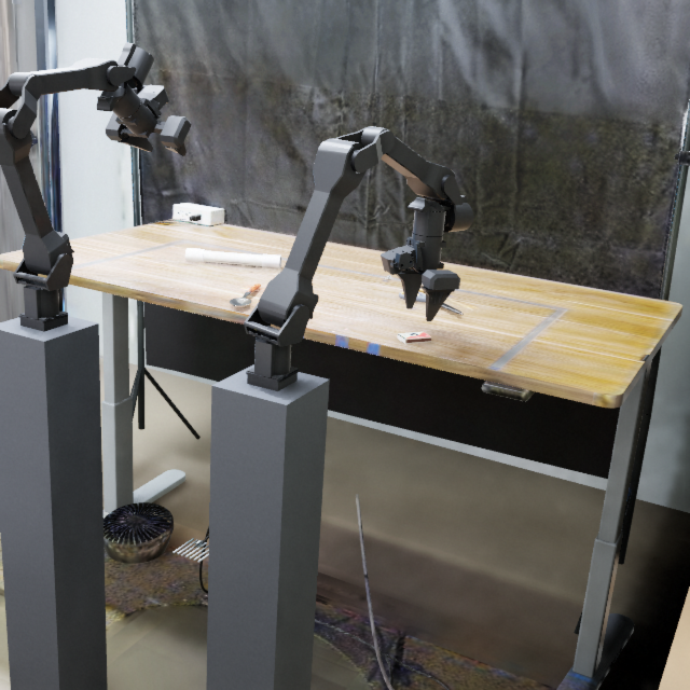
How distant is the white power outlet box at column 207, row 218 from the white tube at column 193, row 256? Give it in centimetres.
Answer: Around 46 cm.
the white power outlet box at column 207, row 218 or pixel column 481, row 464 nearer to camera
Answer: The white power outlet box at column 207, row 218.
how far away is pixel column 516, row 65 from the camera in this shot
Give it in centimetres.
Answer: Around 224 cm.
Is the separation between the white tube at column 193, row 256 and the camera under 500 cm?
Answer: Yes.
